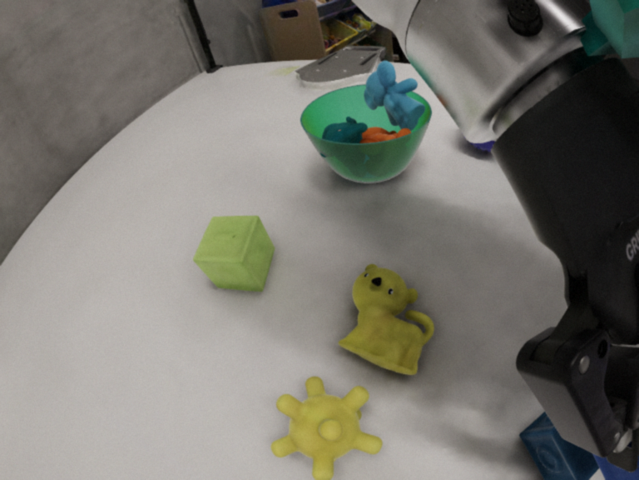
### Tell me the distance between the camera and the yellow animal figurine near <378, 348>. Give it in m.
0.195

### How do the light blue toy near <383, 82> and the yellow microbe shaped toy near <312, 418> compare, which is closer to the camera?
yellow microbe shaped toy

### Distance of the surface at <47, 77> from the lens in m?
0.451

